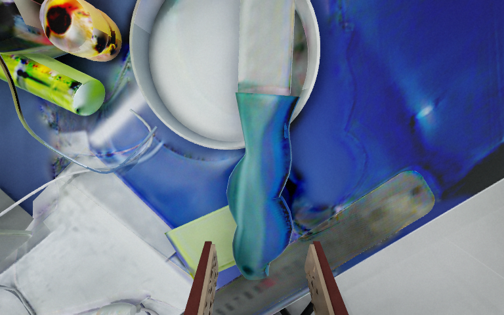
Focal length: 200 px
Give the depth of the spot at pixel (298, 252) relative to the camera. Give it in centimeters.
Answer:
15.8
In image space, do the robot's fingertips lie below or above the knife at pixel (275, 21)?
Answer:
below
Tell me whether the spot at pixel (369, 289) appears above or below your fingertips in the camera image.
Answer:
below
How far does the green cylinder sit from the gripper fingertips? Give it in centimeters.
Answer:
14.1
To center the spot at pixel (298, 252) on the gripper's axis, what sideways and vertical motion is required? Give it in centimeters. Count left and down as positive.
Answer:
[-3.0, 3.8]
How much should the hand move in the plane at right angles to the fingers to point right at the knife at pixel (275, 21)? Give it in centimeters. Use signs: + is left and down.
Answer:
[-0.6, -11.3]
